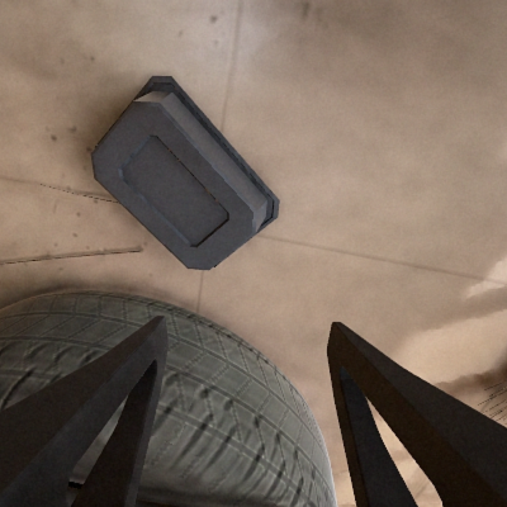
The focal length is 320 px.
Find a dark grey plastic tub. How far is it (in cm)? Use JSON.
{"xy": [202, 167], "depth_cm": 28.7}
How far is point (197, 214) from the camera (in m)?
0.310
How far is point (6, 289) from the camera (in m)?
0.456
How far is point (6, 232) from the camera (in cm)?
41.3
